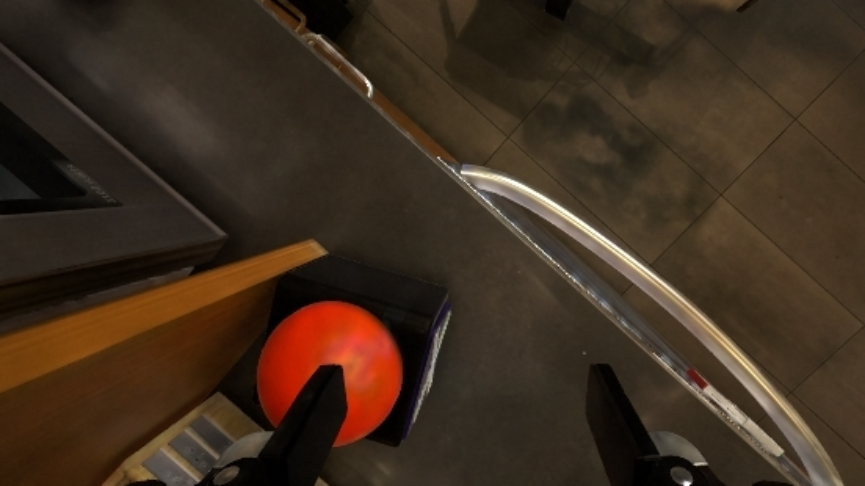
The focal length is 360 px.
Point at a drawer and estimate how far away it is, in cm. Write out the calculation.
Location: (345, 65)
Endpoints: (306, 33), (372, 91)
Span in the image = sqrt((372 - 306)**2 + (91 - 33)**2) = 88 px
Real span ~ 9.5 cm
Distance from the camera = focal length * real span / span in the image = 360 * 9.5 / 88 = 38.9 cm
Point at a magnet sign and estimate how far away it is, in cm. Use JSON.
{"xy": [690, 373], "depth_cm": 37.3}
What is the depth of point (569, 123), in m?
1.115
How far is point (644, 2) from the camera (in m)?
1.068
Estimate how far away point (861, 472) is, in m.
1.152
